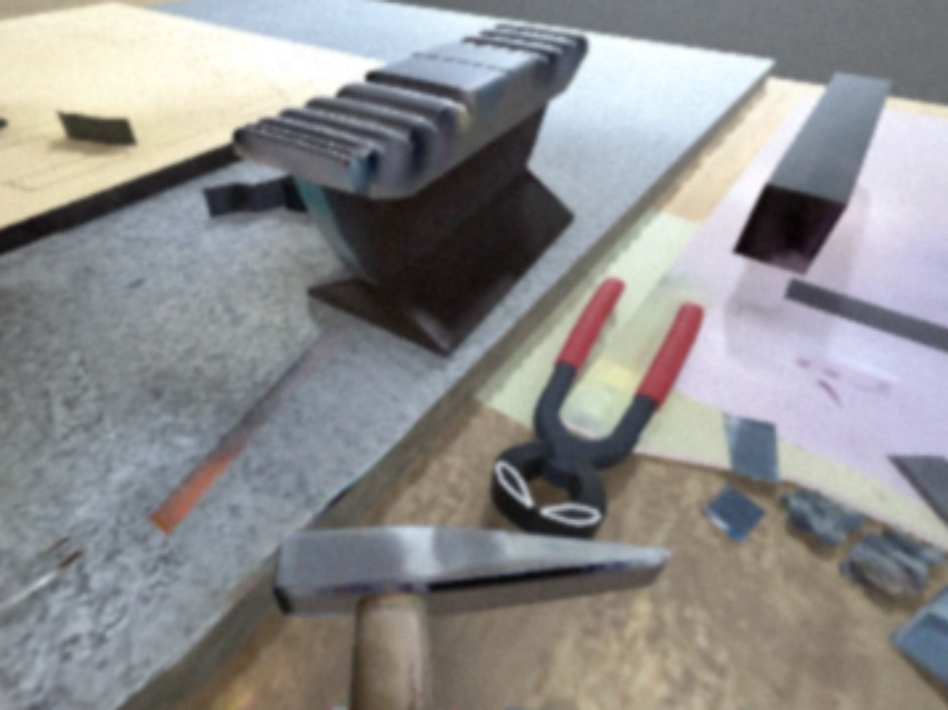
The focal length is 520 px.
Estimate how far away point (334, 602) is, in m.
0.170
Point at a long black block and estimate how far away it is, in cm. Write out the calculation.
Location: (830, 170)
Edge pixels: (784, 153), (853, 187)
Size in pixels = √((853 - 784)² + (187 - 153)²) = 77 px
Actual size ≈ 5.3 cm
Depth = focal length × actual size / size in pixels = 520 × 5.3 / 77 = 35.8 cm
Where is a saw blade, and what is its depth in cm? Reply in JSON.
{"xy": [181, 507], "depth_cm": 22.3}
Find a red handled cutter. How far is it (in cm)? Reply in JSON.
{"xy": [522, 464], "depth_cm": 24.9}
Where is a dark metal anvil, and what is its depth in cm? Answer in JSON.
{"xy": [379, 176], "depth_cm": 21.2}
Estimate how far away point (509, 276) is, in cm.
33.7
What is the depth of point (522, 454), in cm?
25.4
